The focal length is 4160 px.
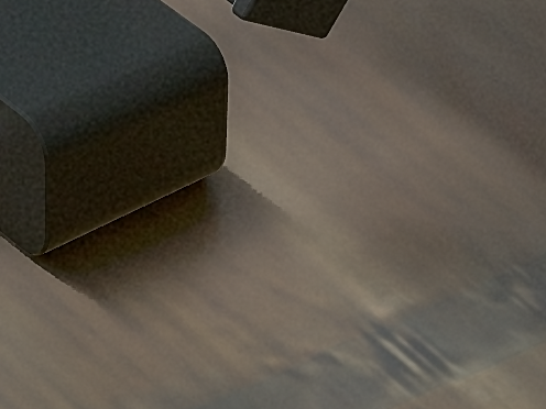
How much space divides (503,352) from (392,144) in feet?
0.208

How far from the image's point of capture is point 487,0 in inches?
32.33

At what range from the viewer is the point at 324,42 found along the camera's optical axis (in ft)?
2.651

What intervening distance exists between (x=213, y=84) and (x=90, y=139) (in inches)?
1.10

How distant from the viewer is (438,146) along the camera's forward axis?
0.782 m

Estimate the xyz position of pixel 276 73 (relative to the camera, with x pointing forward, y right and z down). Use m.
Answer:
(0.799, 0.001, -0.025)

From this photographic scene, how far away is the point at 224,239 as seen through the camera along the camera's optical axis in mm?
757

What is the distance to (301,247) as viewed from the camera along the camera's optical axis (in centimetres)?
75.6

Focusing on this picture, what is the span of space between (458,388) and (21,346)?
0.077 metres

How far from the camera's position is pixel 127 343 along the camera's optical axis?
2.404 feet

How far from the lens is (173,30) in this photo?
0.755m

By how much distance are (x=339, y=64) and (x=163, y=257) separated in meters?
0.070

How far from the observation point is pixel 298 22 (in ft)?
2.433

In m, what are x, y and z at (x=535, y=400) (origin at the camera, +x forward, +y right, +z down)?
(0.724, 0.046, 0.034)

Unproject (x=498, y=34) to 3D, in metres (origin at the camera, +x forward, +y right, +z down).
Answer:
(0.812, 0.044, -0.033)

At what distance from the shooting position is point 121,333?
73.5cm
